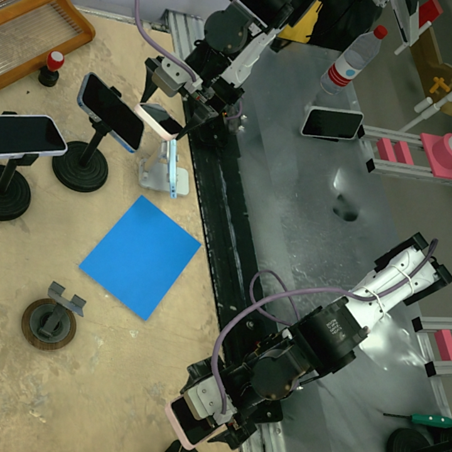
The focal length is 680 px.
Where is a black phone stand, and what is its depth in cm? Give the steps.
Position in the image: (74, 175)
Edges: (70, 141), (107, 175)
Size in pixels = √((107 − 70)² + (175 − 141)²) = 50 px
Real size ≈ 10.0 cm
Depth = focal length × real size / size in pixels = 680 × 10.0 / 50 = 136.0 cm
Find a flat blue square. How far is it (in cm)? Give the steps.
Position in the image: (149, 235)
Edges: (109, 230), (173, 282)
Size in pixels = √((173 − 109)² + (282 − 230)²) = 82 px
Real size ≈ 16.1 cm
Depth = focal length × real size / size in pixels = 680 × 16.1 / 82 = 133.5 cm
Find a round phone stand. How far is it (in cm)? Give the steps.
Position in the image: (48, 323)
Edges: (34, 347), (65, 298)
Size in pixels = √((65 − 34)² + (347 − 298)²) = 58 px
Real size ≈ 10.0 cm
Depth = focal length × real size / size in pixels = 680 × 10.0 / 58 = 117.2 cm
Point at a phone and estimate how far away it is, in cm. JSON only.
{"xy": [160, 120], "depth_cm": 109.9}
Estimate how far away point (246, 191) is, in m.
1.52
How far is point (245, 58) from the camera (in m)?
1.35
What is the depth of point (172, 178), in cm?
131.1
